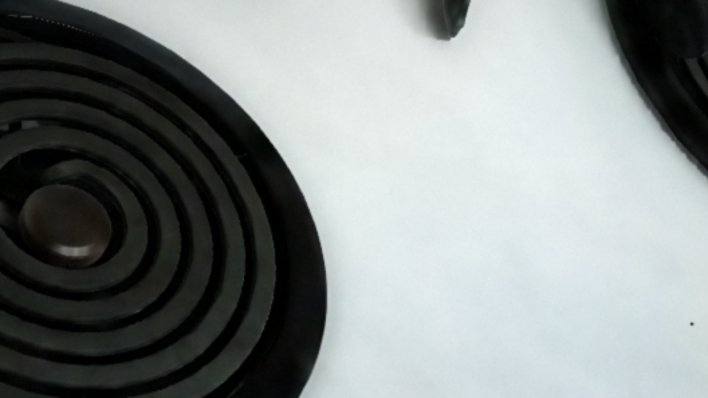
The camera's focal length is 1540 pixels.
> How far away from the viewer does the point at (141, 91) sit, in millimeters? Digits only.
514
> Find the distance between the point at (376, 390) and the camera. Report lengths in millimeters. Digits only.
501
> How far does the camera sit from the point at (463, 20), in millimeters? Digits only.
611
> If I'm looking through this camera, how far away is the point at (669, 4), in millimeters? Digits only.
674
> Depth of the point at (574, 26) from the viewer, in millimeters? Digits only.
674
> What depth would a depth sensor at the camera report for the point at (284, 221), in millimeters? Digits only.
516
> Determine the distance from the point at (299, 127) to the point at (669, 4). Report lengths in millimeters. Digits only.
203
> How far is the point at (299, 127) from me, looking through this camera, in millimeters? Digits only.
559
